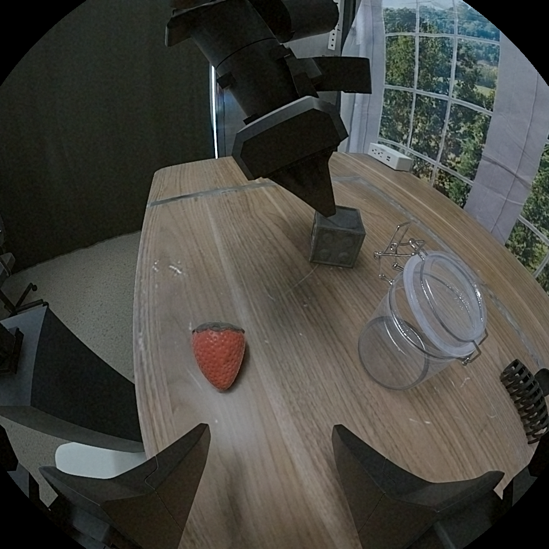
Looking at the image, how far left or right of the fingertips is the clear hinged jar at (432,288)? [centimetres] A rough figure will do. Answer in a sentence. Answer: The TCP must translate sideways to align with the clear hinged jar at (432,288), by 9 centimetres right.
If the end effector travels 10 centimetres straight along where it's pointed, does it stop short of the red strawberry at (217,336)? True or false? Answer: false
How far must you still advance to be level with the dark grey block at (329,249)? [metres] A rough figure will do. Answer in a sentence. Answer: Along where the gripper points, the separation between its tips and the dark grey block at (329,249) is 0.17 metres.
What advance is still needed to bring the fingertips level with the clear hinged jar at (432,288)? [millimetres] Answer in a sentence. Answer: The clear hinged jar at (432,288) lies ahead of the gripper tips, along the gripper axis, by 25 millimetres.
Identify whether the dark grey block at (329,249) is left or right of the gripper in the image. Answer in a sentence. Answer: To line up with the dark grey block at (329,249), the gripper must shift right.
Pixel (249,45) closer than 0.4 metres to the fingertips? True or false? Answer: true
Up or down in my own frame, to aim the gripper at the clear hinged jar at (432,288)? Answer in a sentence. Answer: In the gripper frame, the vertical direction toward the clear hinged jar at (432,288) is up.
